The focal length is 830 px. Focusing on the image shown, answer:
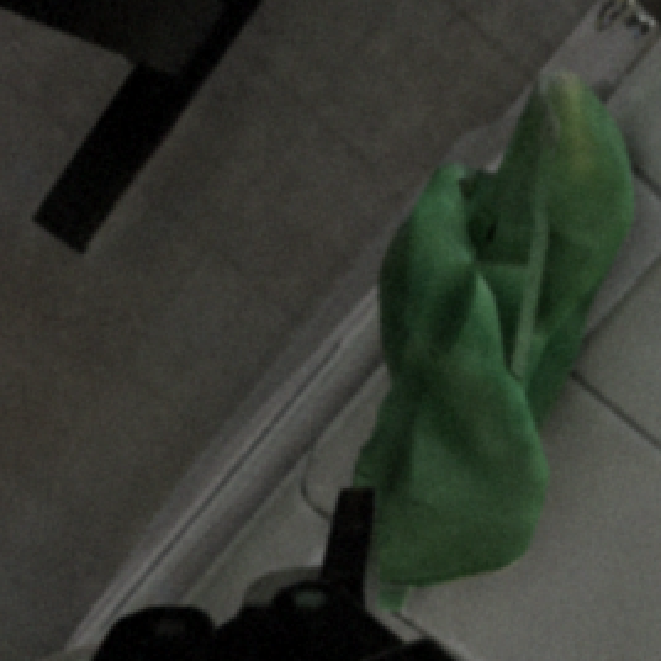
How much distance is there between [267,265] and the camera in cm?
121.0

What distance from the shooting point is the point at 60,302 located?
124.6 centimetres

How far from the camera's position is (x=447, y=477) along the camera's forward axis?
228 millimetres

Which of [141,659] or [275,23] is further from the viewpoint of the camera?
[275,23]

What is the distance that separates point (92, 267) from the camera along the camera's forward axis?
4.043ft

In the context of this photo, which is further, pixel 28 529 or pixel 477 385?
pixel 28 529

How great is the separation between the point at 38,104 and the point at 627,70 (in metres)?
0.930

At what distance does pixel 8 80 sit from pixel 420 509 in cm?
112.4

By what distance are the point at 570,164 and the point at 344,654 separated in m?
0.169

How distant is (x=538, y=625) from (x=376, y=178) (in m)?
0.929

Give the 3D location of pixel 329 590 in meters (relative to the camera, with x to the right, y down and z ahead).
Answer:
(0.000, 0.037, 0.115)

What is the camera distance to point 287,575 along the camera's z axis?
0.132 m

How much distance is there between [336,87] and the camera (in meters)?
1.154

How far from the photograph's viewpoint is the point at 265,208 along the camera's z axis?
1.194m

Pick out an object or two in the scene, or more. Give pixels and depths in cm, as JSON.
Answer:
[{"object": "green cloth", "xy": [509, 344], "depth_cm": 23.0}]

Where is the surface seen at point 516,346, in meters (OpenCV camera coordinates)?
(0.053, 0.005, 0.230)

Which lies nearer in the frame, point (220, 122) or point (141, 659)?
point (141, 659)

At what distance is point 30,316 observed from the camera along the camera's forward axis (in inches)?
49.40
